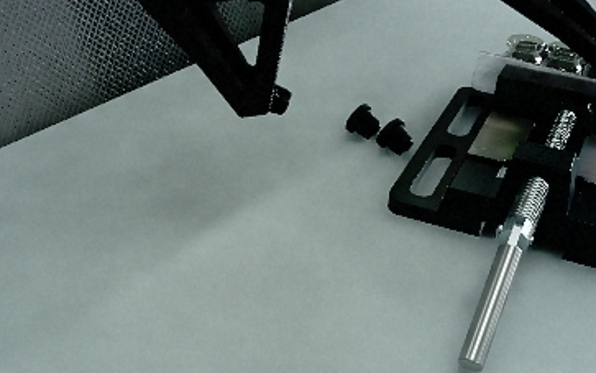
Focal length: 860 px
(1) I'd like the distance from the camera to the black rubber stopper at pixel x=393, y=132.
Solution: 47.5 centimetres
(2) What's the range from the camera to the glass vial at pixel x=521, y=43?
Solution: 49.2 centimetres
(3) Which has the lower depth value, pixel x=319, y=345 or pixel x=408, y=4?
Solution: pixel x=319, y=345
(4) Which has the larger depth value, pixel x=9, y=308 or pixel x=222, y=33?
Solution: pixel x=222, y=33
